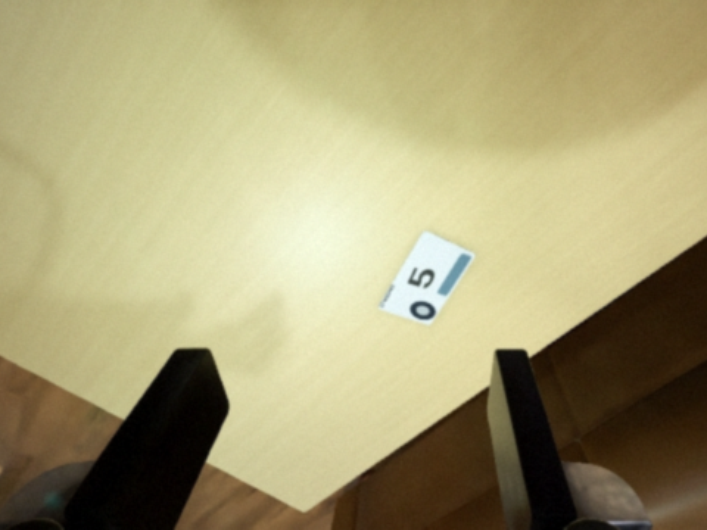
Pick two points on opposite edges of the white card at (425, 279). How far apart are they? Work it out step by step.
Real size ≈ 4.9 cm
Edges: (402, 266), (449, 294)
Size in the image = √((449 - 402)² + (294 - 266)²) = 55 px
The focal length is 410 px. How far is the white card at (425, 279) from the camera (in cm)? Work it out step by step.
Depth = focal length · real size / size in the image = 410 · 4.9 / 55 = 36.5 cm
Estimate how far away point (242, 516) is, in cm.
128.5
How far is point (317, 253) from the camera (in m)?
0.34
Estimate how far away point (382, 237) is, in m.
0.34
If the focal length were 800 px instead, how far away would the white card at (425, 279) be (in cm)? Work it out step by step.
Depth = focal length · real size / size in the image = 800 · 4.9 / 55 = 71.3 cm
